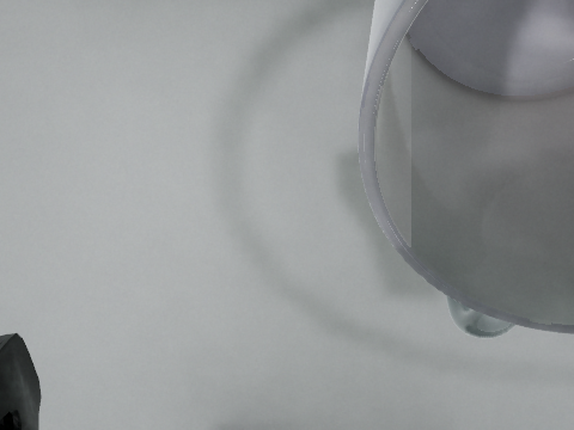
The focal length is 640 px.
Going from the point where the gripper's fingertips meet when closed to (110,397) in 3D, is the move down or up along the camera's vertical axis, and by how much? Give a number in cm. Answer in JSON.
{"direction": "down", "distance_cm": 6.7}

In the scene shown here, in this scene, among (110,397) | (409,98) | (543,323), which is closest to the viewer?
(543,323)

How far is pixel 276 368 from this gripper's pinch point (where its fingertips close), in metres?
0.189

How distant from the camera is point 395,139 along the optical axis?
0.124 metres

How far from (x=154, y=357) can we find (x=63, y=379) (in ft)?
0.177

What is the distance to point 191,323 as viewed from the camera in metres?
0.275

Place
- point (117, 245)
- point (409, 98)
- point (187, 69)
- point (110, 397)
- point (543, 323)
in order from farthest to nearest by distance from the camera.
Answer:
point (110, 397)
point (117, 245)
point (187, 69)
point (409, 98)
point (543, 323)

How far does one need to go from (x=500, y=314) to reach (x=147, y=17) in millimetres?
137

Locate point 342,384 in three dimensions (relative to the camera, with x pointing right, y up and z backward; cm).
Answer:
(2.5, -7.6, -28.6)

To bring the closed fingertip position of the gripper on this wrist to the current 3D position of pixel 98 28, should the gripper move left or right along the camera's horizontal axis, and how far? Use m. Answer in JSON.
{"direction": "left", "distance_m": 0.063}

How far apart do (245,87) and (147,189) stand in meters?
0.058

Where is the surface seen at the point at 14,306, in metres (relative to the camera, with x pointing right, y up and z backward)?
(-0.120, -0.040, -0.285)

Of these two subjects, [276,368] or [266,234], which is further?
[276,368]

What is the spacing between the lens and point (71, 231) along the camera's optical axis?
9.92 inches

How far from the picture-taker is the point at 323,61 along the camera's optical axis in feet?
0.634

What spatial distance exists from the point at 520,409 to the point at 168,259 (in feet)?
0.551

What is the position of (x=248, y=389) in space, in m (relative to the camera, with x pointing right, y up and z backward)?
(-0.018, -0.082, -0.298)

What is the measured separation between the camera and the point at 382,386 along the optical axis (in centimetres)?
28.3

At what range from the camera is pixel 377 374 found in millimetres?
279

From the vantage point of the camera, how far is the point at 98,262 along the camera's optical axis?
0.855 feet

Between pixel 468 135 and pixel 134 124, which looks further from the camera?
pixel 134 124

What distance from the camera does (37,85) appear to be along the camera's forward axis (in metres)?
0.214

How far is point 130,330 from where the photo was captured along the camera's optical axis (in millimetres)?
284

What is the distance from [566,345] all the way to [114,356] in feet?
0.648

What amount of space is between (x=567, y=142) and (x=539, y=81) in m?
0.028

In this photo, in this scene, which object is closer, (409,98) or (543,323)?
(543,323)

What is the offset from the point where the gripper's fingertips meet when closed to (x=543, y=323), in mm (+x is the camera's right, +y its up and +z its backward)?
(41, 4, -11)
